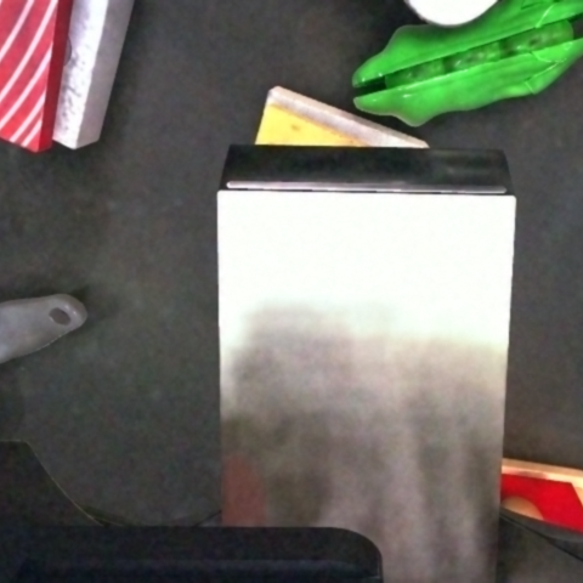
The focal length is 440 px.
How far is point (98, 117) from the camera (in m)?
0.189
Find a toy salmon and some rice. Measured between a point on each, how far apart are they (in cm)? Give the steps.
Toy salmon: at (16, 74), depth ≈ 15.8 cm
Rice: at (89, 37), depth ≈ 16.2 cm
Gap in the image plane ≈ 2.9 cm
Depth gap = 16.2 − 15.8 = 0.4 cm
Distance = √(gap in the image plane² + depth gap²) = √(2.9² + 0.4²) = 2.9 cm
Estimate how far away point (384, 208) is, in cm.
10.8
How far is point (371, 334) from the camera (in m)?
0.109
